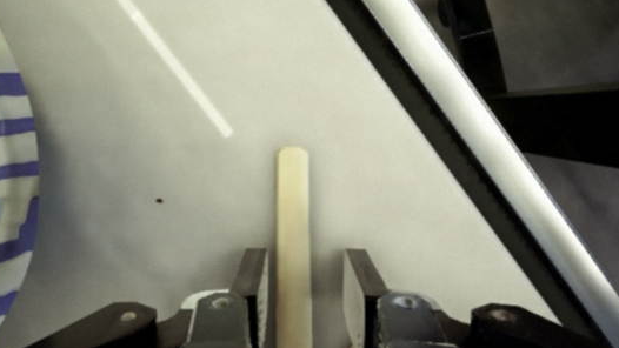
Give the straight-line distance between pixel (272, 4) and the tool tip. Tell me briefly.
Pixel (272, 4) lies roughly 89 mm from the fingertips.

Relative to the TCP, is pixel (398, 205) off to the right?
Yes.

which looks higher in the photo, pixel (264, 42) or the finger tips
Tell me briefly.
Pixel (264, 42) is higher in the photo.

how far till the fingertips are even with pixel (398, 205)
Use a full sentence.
Looking down the gripper's axis, the fingertips are behind pixel (398, 205) by 6 mm.

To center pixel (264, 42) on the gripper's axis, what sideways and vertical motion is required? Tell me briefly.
Go 13 mm to the left and 76 mm up.

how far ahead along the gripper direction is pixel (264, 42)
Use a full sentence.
Measured along the approach axis, the fingertips are short of pixel (264, 42) by 6 mm.

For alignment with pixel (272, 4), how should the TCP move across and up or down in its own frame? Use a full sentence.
Move the gripper 10 mm to the left and 88 mm up.

